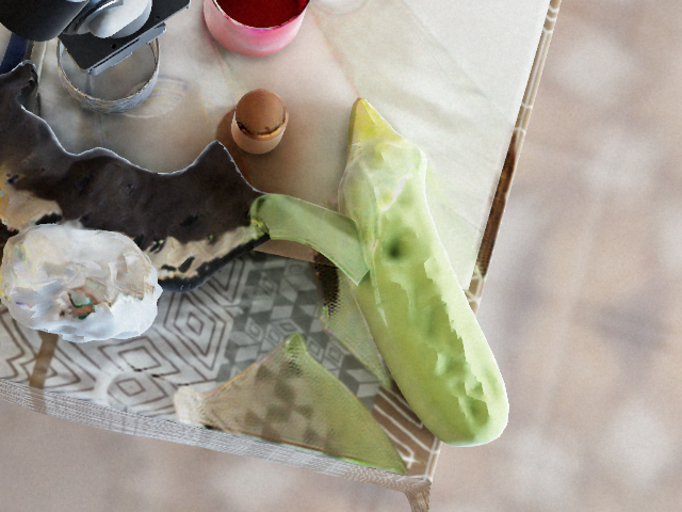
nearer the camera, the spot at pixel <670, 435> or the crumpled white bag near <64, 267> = crumpled white bag near <64, 267>
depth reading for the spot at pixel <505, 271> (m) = 2.71
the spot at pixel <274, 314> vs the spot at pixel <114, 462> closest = spot at pixel <274, 314>
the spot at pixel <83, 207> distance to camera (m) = 1.80
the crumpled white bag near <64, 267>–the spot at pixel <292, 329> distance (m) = 0.21
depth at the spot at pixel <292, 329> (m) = 1.87
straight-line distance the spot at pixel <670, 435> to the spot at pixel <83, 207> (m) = 1.12
